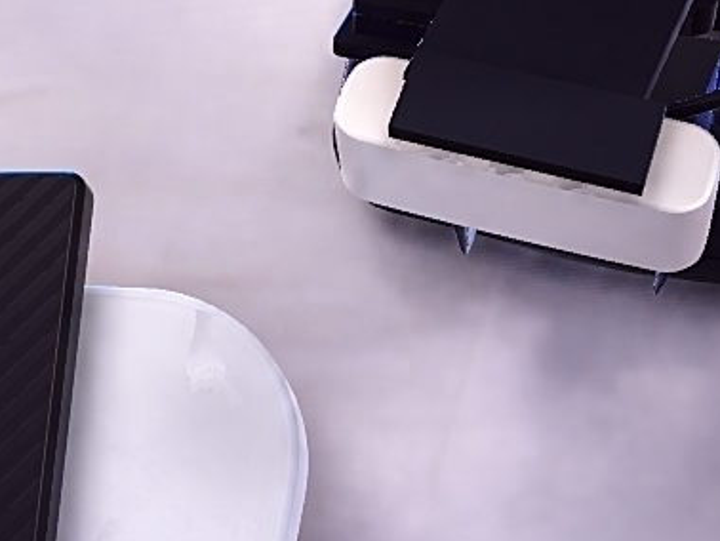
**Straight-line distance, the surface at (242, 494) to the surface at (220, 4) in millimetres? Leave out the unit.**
182

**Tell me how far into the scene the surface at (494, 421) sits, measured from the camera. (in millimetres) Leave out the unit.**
477

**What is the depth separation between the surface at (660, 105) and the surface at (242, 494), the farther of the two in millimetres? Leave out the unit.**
86

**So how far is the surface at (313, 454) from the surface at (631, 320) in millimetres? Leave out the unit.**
98

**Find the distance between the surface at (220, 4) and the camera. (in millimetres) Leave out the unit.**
535

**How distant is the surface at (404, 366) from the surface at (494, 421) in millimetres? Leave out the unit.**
31

